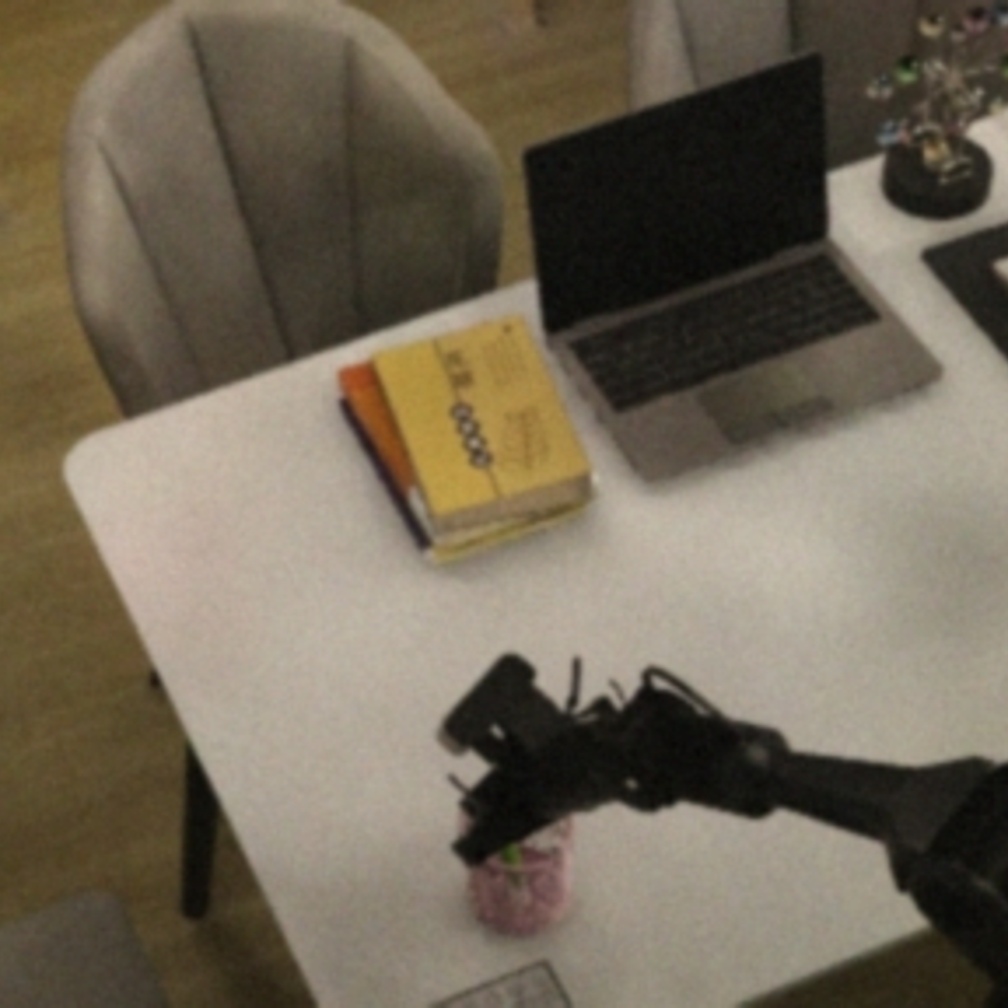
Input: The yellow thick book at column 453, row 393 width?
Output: 0.5 ft
